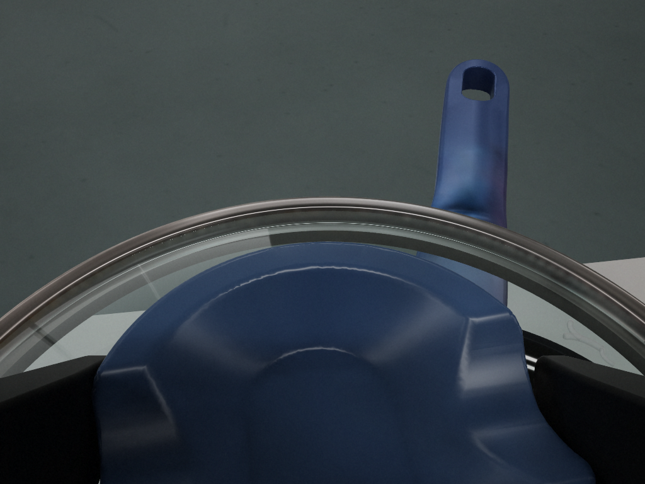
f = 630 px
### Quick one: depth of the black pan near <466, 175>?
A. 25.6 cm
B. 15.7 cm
A. 25.6 cm

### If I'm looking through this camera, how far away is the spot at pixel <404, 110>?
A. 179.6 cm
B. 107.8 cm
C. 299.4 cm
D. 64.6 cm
A. 179.6 cm

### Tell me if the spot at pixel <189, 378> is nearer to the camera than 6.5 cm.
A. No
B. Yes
A. No

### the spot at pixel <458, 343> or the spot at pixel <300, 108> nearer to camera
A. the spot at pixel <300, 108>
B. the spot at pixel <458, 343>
B. the spot at pixel <458, 343>

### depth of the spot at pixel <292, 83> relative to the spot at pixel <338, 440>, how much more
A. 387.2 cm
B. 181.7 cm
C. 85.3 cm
B. 181.7 cm

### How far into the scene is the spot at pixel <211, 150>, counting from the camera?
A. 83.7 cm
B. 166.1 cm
B. 166.1 cm

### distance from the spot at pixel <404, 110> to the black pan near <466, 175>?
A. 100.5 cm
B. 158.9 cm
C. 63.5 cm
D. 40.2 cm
B. 158.9 cm

